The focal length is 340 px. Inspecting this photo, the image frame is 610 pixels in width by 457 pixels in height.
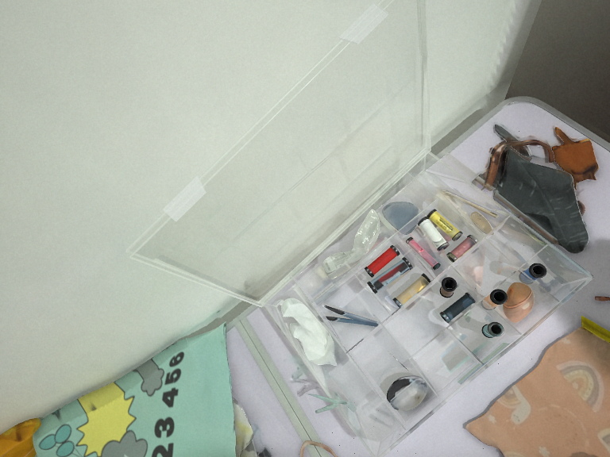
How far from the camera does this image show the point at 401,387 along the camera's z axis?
44.9 centimetres

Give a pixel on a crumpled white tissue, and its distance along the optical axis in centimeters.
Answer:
[314,348], 47.0 centimeters

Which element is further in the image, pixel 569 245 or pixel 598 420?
pixel 569 245

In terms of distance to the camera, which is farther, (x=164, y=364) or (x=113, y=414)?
(x=164, y=364)

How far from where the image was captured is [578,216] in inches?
18.33

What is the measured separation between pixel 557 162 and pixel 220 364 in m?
0.590

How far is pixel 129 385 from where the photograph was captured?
52.1 cm

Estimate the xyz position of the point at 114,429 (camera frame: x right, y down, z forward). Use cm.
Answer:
(-26.3, 27.8, 47.0)

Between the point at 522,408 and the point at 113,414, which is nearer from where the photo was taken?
the point at 522,408

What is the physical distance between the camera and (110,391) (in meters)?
0.521

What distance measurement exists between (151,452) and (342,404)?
0.878 feet

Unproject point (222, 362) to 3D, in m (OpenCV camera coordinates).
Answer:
(-0.128, 0.209, 0.531)

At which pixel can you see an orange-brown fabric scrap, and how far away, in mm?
(569, 156), 495 mm

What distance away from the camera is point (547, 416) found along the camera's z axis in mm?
404

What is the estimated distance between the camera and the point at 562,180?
0.475 meters

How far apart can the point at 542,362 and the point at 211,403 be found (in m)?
0.446

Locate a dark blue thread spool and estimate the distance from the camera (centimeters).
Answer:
(459,306), 45.9 centimeters

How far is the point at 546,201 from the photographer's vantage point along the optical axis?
18.55 inches

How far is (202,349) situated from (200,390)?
0.062 m

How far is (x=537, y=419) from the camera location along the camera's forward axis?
16.00 inches
